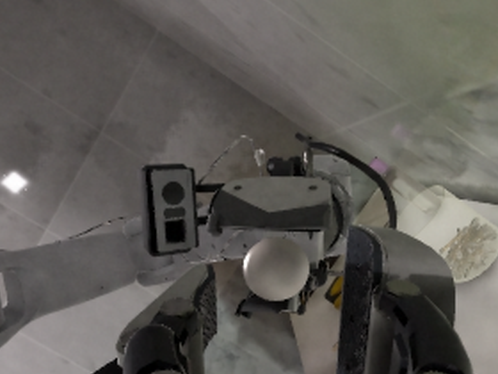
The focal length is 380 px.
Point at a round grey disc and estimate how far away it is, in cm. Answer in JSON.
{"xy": [267, 260], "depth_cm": 16.9}
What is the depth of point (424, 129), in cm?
38.1
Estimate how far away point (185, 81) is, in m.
0.789
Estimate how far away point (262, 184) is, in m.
0.203
